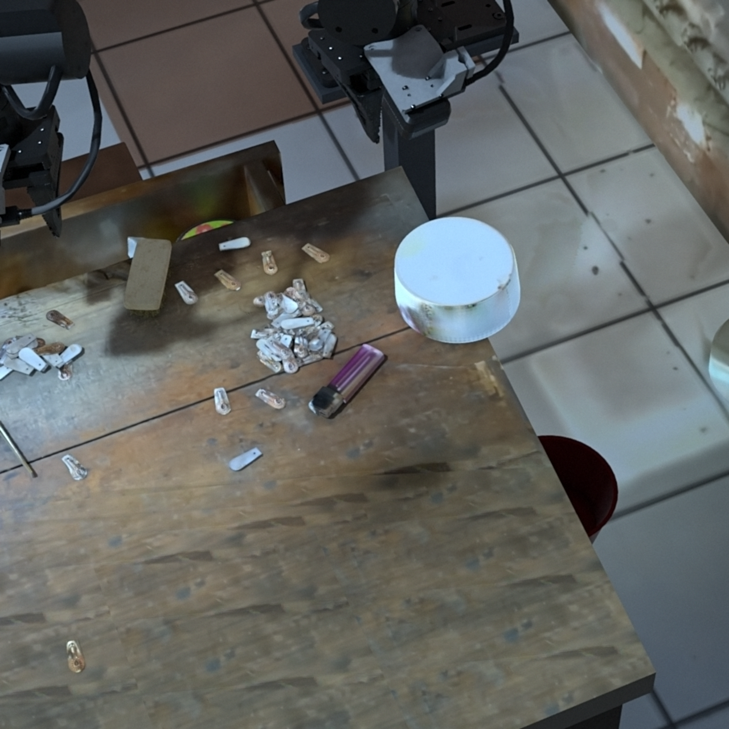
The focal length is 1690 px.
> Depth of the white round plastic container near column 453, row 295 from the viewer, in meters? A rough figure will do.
1.4
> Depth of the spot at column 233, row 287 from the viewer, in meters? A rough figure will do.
1.5
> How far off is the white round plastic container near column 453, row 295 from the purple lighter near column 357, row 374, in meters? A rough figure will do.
0.1
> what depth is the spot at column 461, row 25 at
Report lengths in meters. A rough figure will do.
1.7
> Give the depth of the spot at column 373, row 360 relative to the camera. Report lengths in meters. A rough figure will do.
1.4
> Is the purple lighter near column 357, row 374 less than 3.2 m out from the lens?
yes
